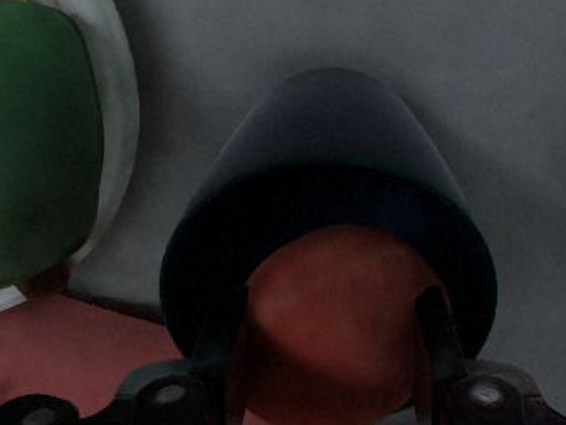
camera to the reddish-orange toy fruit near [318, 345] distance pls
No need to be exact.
14 centimeters
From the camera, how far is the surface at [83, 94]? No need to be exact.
18 centimeters
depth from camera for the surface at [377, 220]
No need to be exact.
23 centimeters
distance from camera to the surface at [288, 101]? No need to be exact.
18 centimeters
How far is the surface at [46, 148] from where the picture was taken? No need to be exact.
17 centimeters
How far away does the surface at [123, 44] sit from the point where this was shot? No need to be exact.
20 centimeters
